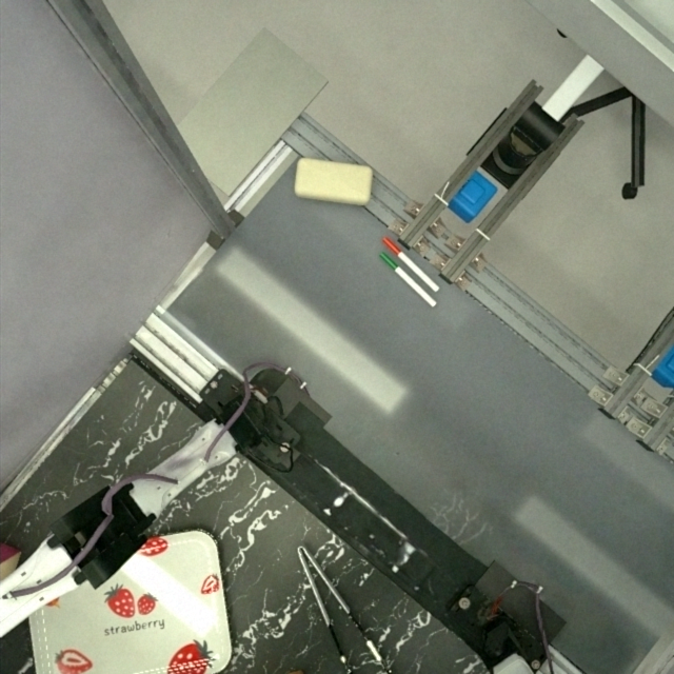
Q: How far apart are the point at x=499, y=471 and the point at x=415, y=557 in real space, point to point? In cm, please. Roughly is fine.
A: Roughly 23 cm.
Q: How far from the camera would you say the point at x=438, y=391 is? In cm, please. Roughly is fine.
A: Roughly 107 cm.
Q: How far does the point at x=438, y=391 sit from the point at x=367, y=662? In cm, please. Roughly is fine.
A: Roughly 52 cm.
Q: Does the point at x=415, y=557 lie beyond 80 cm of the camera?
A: Yes.
